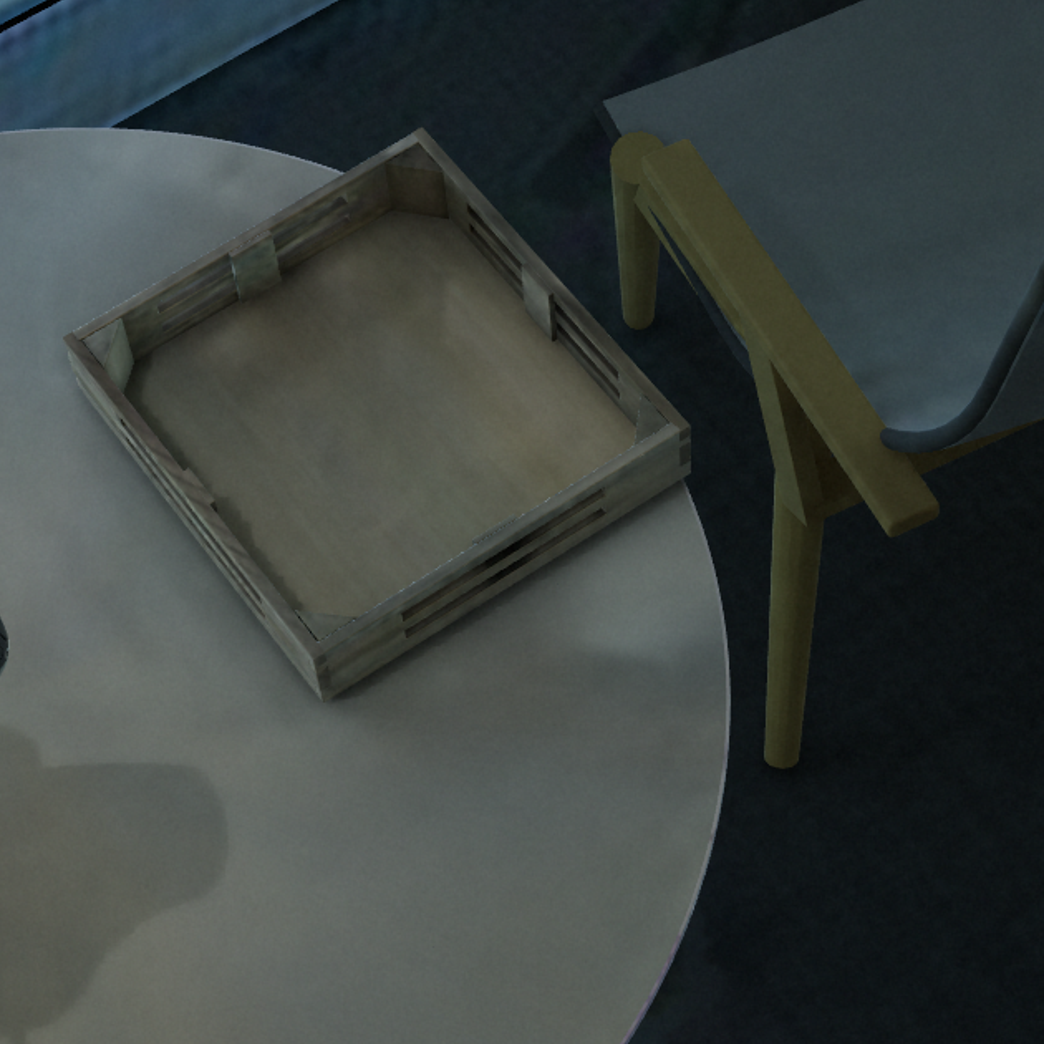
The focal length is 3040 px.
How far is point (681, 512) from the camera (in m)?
1.915
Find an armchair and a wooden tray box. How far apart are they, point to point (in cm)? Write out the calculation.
Armchair: at (985, 126), depth ≈ 291.9 cm
Wooden tray box: at (385, 428), depth ≈ 195.9 cm
Gap in the image plane ≈ 68.4 cm
Depth gap = 291.9 - 195.9 = 96.0 cm
Straight-line distance = √(gap in the image plane² + depth gap²) = √(68.4² + 96.0²) = 117.9 cm
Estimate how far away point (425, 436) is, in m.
1.954
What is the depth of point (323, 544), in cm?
192.0
